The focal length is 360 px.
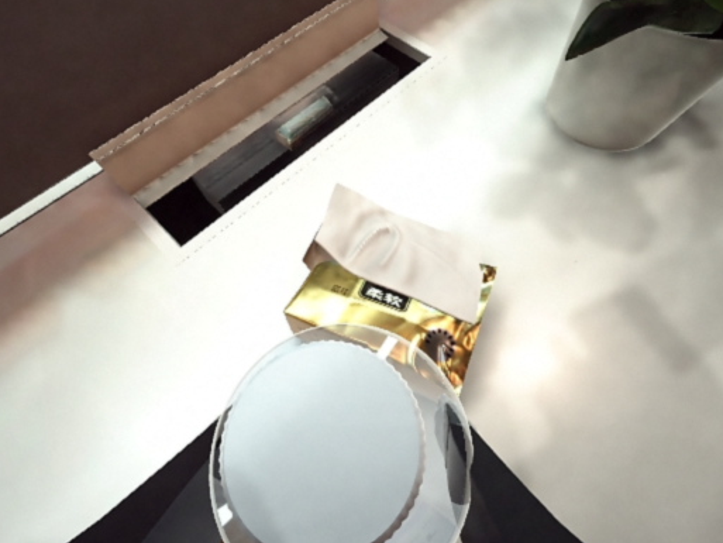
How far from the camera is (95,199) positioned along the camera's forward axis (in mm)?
367

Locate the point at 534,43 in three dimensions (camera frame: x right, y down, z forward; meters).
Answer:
(0.220, -0.289, 0.454)

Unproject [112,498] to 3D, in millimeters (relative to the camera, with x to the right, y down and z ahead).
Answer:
(-177, 161, 257)

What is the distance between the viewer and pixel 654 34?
269 mm

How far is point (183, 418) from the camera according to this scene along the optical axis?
0.912 ft

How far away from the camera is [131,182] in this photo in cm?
35.9

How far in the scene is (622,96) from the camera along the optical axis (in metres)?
0.317

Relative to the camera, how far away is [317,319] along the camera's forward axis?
0.250 metres

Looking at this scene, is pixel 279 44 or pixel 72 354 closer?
pixel 72 354

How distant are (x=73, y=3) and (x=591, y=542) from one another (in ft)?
1.767

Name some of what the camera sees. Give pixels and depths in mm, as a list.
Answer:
- cable hatch lid (168,140): 362 mm

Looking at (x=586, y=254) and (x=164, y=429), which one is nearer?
(x=164, y=429)

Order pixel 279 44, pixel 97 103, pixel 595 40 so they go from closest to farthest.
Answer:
pixel 595 40 < pixel 97 103 < pixel 279 44

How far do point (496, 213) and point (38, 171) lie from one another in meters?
0.428

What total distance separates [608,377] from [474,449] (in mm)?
269

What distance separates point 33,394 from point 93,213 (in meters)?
0.170

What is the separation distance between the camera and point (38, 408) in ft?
0.931

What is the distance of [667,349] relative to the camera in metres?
0.291
